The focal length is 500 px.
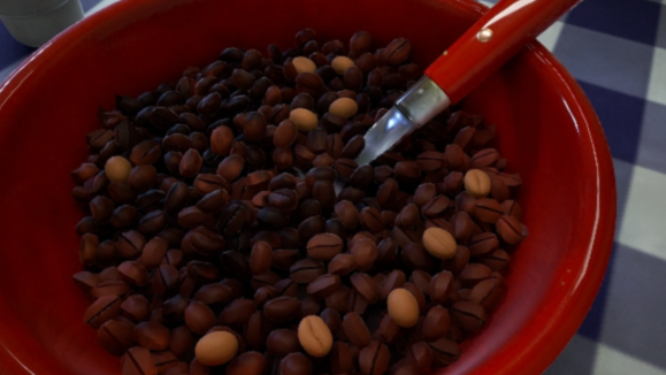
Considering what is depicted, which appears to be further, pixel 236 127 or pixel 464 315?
pixel 236 127

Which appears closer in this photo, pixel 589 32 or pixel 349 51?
pixel 349 51

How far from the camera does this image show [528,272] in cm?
12.6

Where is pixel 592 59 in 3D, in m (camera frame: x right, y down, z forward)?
(0.123, -0.061, 0.233)

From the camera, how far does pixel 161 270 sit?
5.26 inches

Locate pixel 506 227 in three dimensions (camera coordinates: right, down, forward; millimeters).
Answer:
(49, 11, 141)

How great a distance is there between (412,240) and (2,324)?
98 mm

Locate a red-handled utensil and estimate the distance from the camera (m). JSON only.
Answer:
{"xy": [480, 61], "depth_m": 0.147}

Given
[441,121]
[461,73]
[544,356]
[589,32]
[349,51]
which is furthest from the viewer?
[589,32]

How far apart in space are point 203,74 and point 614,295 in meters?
0.159

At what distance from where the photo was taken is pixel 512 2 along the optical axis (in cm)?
14.7

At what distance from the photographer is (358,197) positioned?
15.1 cm

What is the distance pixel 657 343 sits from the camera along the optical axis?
152 millimetres

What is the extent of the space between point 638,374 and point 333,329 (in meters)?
0.095

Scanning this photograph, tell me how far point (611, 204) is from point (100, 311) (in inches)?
4.99

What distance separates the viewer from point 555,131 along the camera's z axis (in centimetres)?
13.7

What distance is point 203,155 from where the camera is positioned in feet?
0.536

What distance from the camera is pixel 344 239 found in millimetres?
144
